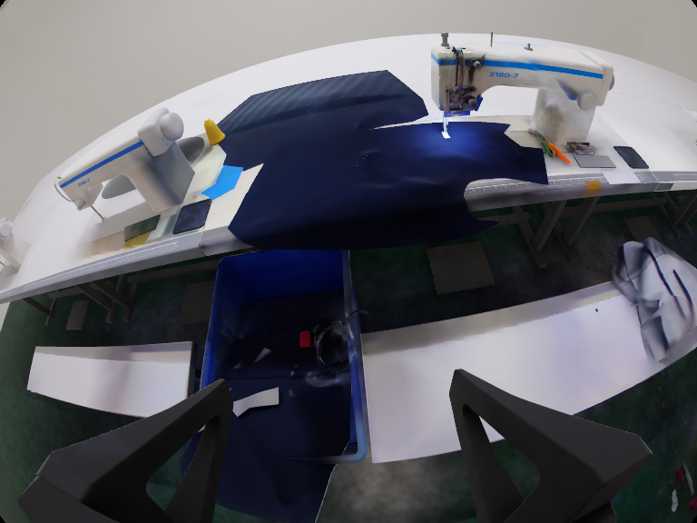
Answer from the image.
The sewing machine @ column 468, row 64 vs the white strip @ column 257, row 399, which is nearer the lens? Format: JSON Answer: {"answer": "sewing machine"}
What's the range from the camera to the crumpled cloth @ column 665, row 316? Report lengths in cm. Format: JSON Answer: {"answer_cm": 47.7}
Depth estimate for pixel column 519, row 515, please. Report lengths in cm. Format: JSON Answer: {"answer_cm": 4.9}
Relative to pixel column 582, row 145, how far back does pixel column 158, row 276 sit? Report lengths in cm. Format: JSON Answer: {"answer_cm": 85.0}
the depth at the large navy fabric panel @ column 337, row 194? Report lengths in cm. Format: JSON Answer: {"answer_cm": 58.8}
